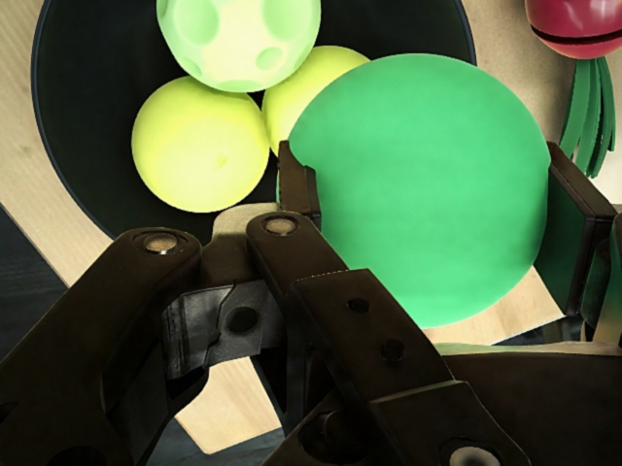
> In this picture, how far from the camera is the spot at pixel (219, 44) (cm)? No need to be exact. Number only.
26
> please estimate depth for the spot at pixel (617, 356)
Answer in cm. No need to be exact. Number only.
9
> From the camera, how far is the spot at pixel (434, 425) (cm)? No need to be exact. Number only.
7
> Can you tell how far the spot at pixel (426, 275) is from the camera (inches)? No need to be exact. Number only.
5
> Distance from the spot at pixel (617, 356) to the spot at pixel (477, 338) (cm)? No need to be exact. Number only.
35
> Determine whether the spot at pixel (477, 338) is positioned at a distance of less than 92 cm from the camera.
yes
